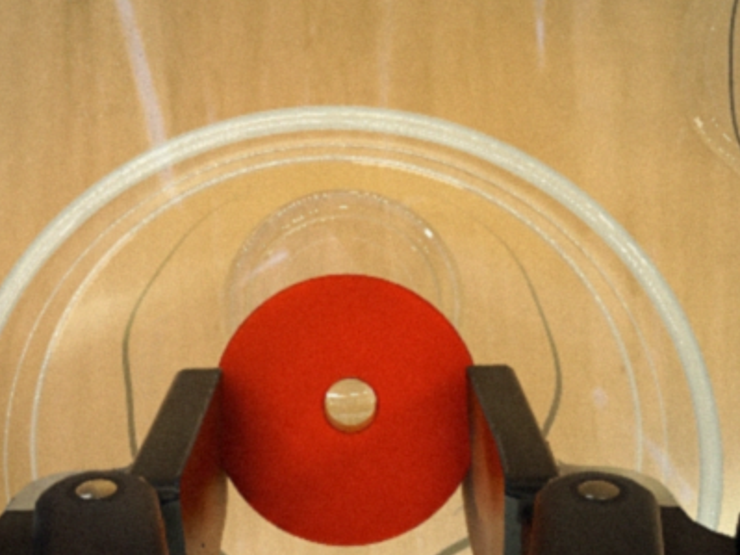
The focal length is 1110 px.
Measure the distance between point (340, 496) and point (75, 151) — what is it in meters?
0.117

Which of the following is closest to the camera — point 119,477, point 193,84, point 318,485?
point 119,477

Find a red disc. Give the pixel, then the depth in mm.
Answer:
(390,450), 150 mm

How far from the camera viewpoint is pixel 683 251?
9.42 inches

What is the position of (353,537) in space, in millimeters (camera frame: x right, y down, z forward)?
(-2, 35, 149)

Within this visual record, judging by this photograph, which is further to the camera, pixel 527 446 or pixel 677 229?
pixel 677 229

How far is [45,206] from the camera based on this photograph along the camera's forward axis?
23.6cm

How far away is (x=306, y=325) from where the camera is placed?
150mm

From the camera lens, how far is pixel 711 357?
9.60 inches

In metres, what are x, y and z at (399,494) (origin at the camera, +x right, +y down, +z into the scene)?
(0.004, 0.029, 0.149)

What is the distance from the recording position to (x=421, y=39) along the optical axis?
23.0 cm

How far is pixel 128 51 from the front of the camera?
23.0cm

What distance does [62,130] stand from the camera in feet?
0.765

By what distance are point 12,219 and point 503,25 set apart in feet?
0.367

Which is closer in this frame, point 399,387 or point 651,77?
point 399,387

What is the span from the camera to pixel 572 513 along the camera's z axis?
0.105 meters

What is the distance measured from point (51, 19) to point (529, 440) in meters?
0.150

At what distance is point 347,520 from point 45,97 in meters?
0.127
